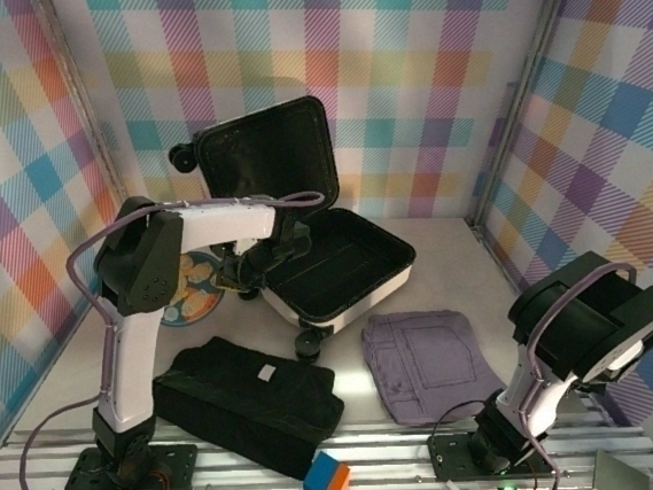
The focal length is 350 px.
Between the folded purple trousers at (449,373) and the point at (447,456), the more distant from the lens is the folded purple trousers at (449,373).
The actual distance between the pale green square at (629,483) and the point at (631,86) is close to 0.715m.
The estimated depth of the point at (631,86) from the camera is 0.691m.
